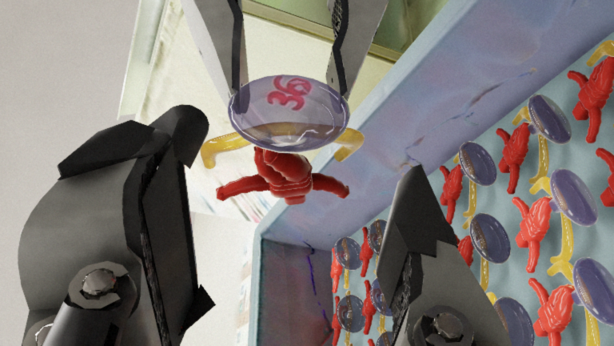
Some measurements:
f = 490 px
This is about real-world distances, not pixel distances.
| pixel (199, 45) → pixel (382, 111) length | 0.227 m |
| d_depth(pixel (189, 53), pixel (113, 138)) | 0.450 m |
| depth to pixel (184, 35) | 0.517 m |
